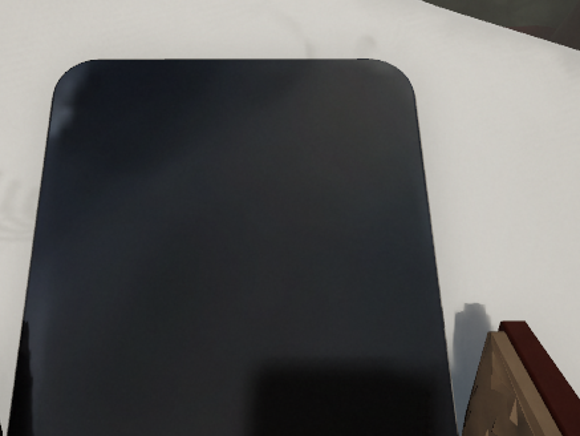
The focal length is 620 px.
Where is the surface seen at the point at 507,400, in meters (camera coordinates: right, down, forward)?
(0.028, 0.024, 0.084)

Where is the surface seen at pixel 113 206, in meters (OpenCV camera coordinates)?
(-0.032, -0.002, 0.109)

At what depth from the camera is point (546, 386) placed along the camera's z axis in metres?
0.081

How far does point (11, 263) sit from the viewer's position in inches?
4.69

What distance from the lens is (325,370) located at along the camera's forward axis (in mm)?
101

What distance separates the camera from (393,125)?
0.119 meters

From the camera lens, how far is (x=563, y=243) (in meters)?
0.130

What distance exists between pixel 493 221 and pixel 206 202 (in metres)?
0.060

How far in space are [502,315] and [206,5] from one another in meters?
0.094

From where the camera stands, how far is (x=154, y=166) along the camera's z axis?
11.2 cm

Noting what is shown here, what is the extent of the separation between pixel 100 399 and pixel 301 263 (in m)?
0.040

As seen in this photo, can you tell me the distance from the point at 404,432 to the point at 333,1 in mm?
99

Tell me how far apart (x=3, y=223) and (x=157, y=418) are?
0.178 ft

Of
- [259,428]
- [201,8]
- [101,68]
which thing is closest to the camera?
[259,428]

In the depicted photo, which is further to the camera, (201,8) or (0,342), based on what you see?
(201,8)

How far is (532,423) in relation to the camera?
0.078 meters

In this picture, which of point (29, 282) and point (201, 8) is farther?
point (201, 8)

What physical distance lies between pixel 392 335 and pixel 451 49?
75mm

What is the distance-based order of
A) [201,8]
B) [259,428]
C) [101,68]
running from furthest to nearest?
1. [201,8]
2. [101,68]
3. [259,428]

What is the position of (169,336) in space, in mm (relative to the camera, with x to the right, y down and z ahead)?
(-20, 20, 101)

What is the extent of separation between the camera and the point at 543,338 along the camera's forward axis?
0.404 feet

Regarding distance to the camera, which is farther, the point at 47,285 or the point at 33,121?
the point at 33,121

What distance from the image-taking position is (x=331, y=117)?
0.118 meters
